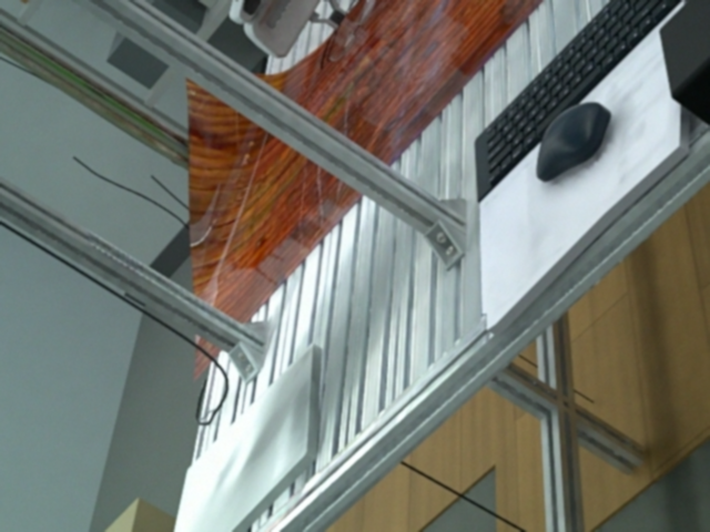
As the crow flies, the glasses at [350, 39] to the dark computer mouse at [581, 129] is 1.0 metres.
The range from the camera to the glasses at [350, 39] is 2.6 metres.
Ranking pixel [637, 400] and the dark computer mouse at [581, 129] by depth, the farther comes out as pixel [637, 400].
